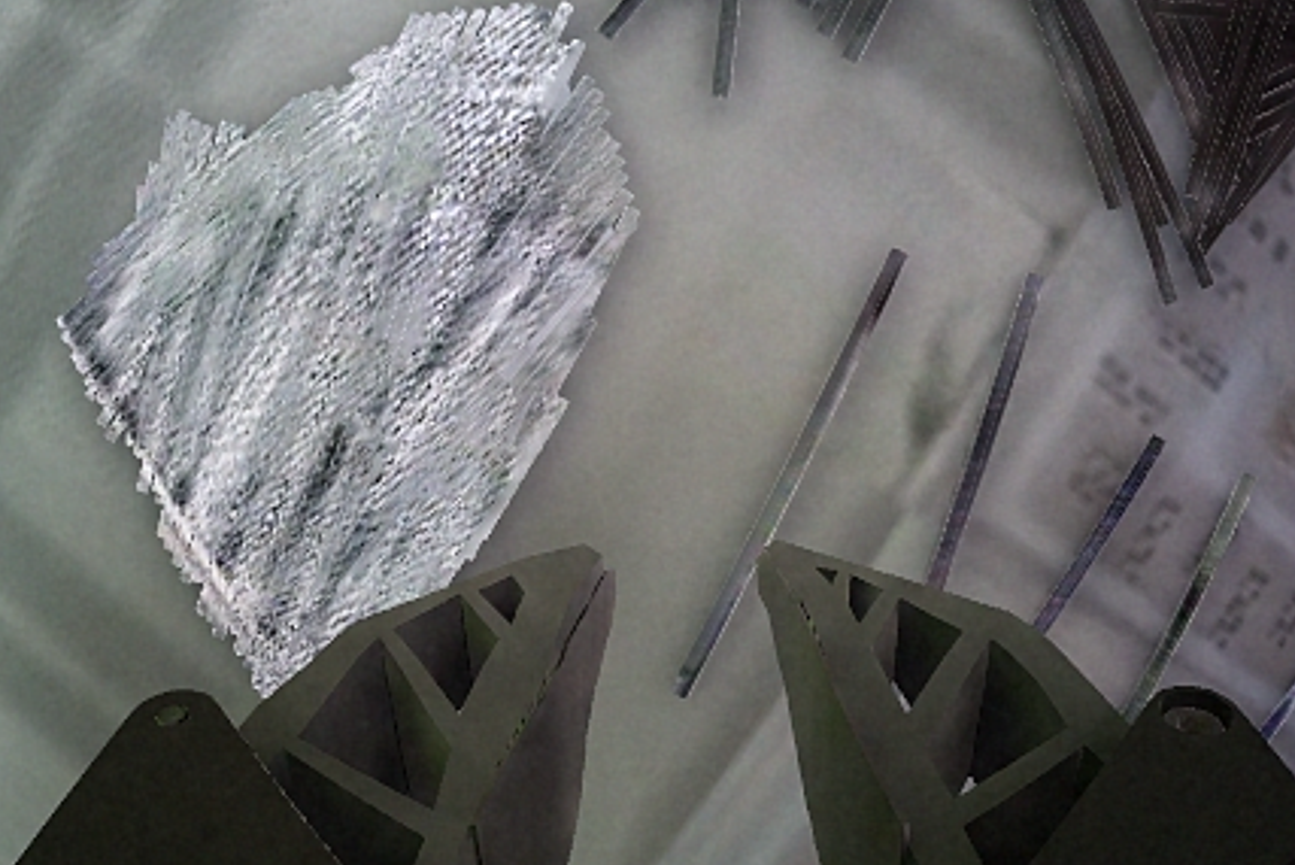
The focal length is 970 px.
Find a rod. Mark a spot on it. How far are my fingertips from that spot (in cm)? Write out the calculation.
Where the fingertips would meet: pixel (685, 576), depth ~ 12.4 cm
Rod: pixel (793, 465), depth ~ 21.9 cm
Ahead = object depth - fingertip depth = 21.9 - 12.4 = 9.5 cm
Right of the fingertips ~ 2.0 cm
Down from the fingertips ~ -0.2 cm
Distance = sqrt(ahead**2 + right**2 + down**2) = sqrt(9.5**2 + 2.0**2 + (-0.2)**2) = 9.7 cm
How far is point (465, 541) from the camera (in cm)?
21.1
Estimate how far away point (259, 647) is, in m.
0.205
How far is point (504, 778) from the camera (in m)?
0.065
